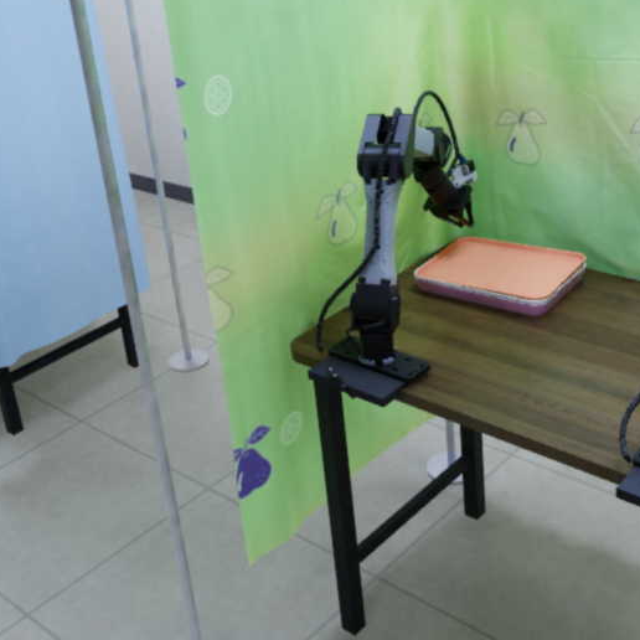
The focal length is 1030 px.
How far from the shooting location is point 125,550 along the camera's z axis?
8.922 feet

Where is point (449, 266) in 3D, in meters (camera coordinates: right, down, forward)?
(0.281, -0.120, 2.252)

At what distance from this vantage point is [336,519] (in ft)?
7.375

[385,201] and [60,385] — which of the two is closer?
[385,201]

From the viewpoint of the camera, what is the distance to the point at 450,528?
105.37 inches

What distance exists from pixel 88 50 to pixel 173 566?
1.465 meters

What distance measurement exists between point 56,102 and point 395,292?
151.6cm

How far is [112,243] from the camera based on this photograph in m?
3.243

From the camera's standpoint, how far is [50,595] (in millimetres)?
2592

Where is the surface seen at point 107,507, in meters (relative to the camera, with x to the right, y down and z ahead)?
(-0.589, 0.515, 2.884)

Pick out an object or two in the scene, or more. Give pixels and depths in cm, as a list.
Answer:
- orange tray (462, 259): 227.0 cm

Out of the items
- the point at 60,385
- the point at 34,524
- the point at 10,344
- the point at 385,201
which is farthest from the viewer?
the point at 60,385

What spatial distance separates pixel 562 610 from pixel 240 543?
81.2 cm

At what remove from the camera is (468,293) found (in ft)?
6.994

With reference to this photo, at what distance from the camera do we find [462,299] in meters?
2.161

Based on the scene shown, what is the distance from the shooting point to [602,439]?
169.3cm

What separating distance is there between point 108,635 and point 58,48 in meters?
1.612
